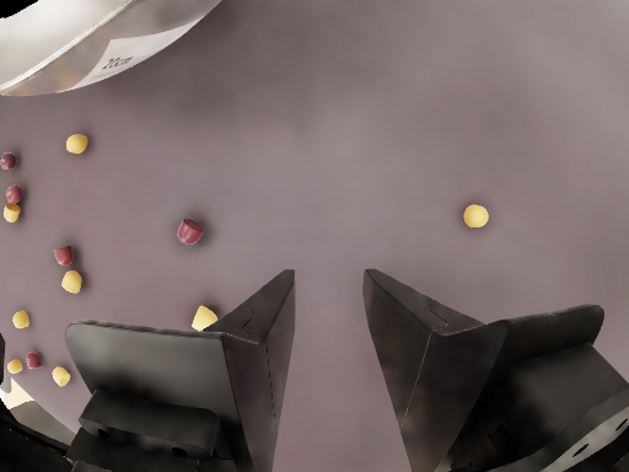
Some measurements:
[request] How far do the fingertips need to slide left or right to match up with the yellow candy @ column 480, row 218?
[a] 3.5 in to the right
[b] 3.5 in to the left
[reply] [a]
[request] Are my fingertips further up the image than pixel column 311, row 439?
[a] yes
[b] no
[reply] [a]
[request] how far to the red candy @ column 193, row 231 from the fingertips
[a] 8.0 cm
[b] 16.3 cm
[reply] [a]
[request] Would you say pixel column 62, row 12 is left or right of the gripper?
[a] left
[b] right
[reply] [a]
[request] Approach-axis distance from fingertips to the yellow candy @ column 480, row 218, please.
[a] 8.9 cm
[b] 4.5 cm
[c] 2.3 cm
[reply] [b]
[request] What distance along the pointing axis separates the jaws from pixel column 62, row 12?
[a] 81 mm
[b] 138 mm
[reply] [a]
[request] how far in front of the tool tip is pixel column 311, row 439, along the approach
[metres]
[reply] 0.015 m.
